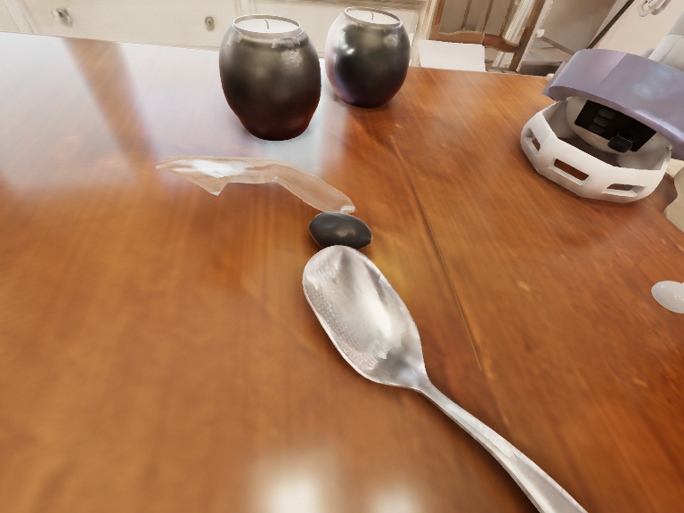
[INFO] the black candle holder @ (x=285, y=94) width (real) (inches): 2.4
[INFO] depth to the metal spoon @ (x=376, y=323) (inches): 5.3
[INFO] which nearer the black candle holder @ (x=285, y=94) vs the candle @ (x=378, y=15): black candle holder
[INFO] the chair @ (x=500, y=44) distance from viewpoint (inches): 50.4
